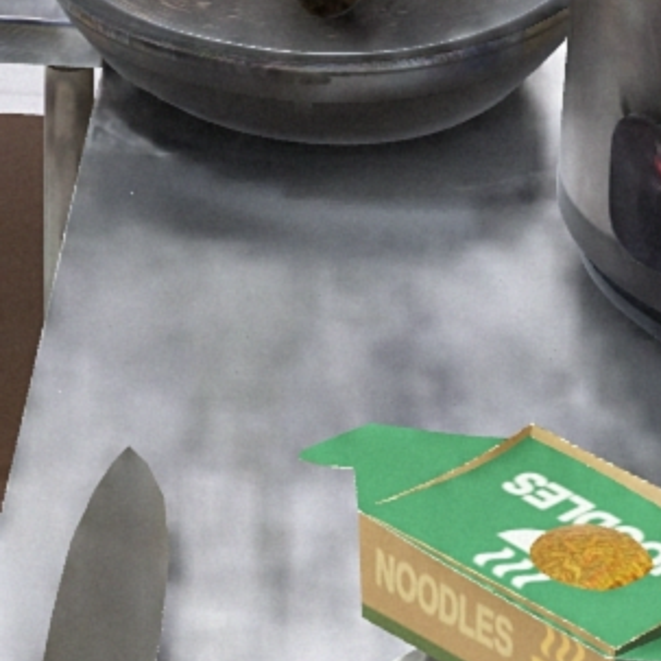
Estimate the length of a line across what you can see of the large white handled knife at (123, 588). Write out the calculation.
True size ≈ 5.5 cm
Opposite edges: (61, 578), (165, 595)
Apparent size = √((165 − 61)² + (595 − 578)²) = 105 px
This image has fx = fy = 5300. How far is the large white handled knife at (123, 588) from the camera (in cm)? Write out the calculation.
Distance = focal length × true size ÷ apparent size = 5300 × 5.5 ÷ 105 = 277.6 cm
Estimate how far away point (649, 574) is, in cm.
258.0
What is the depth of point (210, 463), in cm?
283.3
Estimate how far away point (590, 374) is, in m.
2.94
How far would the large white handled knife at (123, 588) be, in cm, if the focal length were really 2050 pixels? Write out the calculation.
Distance = focal length × true size ÷ apparent size = 2050 × 5.5 ÷ 105 = 107.4 cm
